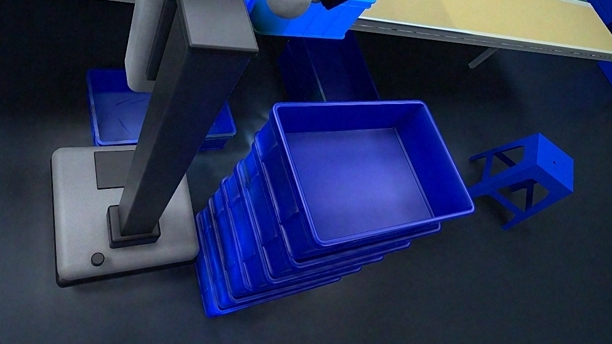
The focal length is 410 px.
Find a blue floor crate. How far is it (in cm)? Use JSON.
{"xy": [384, 165], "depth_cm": 133.4}
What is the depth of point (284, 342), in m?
1.690
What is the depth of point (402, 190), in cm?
131.6
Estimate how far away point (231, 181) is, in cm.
133.9
